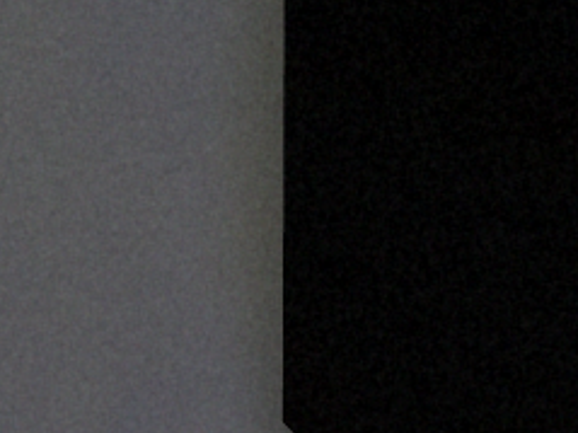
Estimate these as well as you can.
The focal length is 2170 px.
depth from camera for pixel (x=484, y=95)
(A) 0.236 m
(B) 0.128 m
B
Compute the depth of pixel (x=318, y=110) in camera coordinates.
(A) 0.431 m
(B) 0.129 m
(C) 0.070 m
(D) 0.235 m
B
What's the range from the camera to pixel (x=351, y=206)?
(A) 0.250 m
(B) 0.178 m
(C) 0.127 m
C
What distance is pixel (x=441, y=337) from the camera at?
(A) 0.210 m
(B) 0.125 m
B
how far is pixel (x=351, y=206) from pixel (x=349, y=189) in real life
0.001 m
